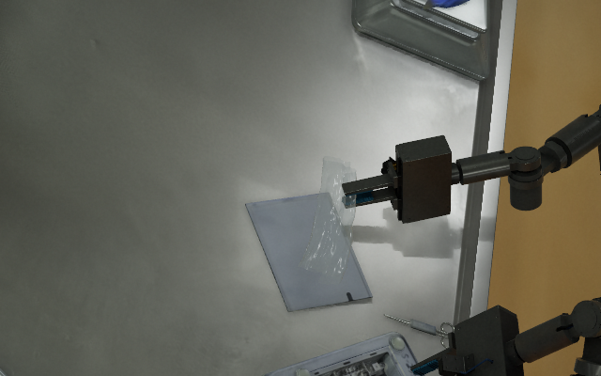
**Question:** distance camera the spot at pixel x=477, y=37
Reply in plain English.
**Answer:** 3.58 meters or so.

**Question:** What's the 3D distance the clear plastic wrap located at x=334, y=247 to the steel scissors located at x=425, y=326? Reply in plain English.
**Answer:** About 0.27 meters apart.

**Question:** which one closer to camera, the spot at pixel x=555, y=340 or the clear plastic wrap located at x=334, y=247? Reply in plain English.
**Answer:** Pretty sure it's the spot at pixel x=555, y=340.

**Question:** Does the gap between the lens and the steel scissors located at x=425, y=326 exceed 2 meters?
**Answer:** Yes

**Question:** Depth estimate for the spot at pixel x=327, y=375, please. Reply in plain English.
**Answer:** Somewhere near 2.99 meters.

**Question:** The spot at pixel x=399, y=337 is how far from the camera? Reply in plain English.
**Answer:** Around 3.07 meters.

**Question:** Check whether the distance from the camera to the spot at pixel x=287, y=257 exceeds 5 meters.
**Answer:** No

